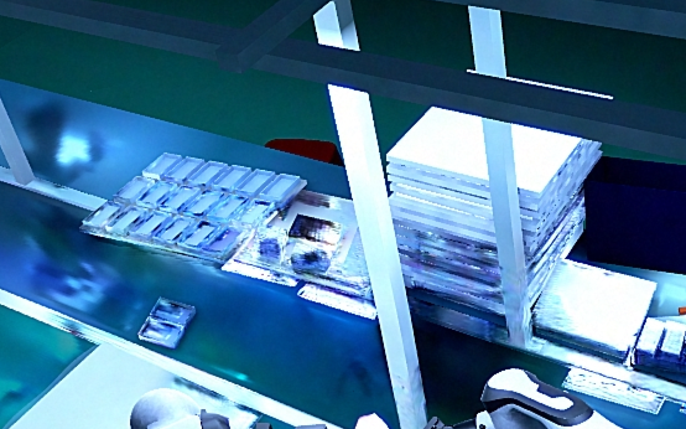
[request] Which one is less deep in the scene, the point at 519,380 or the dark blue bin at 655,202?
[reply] That would be the point at 519,380.
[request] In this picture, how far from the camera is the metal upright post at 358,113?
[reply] It's about 1.74 m away.
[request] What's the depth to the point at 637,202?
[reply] It's roughly 2.57 m from the lens.
